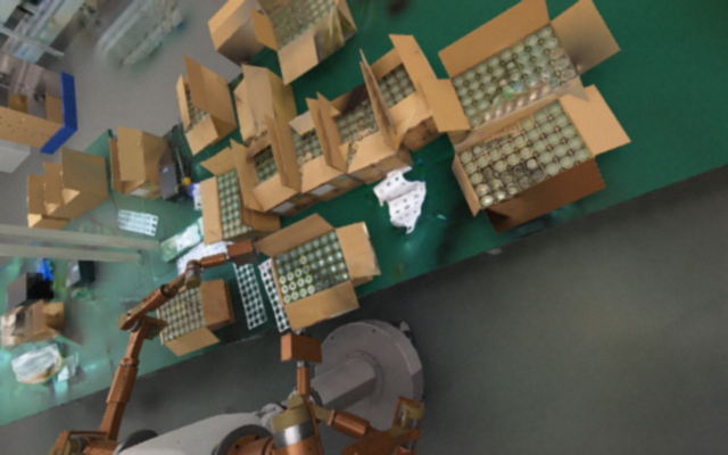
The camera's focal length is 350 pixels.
Where along the depth axis is the packed carton seen at [306, 51], counting from the camera, in meters? -> 1.37 m
Could you work out the distance between the packed carton seen at [306, 51] and point [116, 344], in meters? -> 1.91 m
Let me know the depth of point [398, 370]. I need it in meters. -> 1.61 m
Length of the straight line joining point [478, 246] and point [328, 75], in meters? -> 0.95 m
What's the 3D distance point [470, 156] to point [398, 370], in meters? -> 1.06 m
